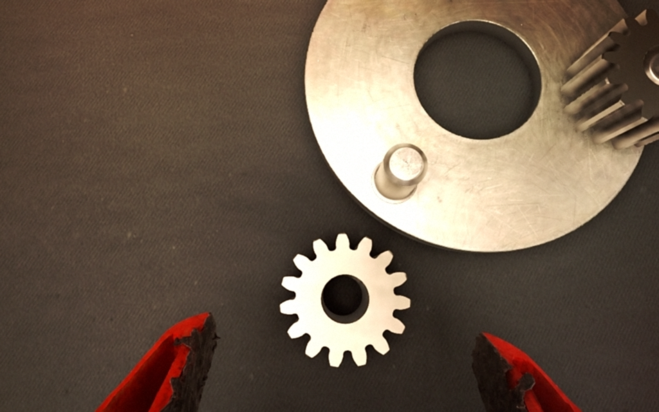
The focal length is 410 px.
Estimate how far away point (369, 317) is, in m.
0.131
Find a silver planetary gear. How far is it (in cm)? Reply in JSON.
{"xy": [375, 302], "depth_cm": 13.2}
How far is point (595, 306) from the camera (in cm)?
15.7
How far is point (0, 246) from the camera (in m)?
0.160
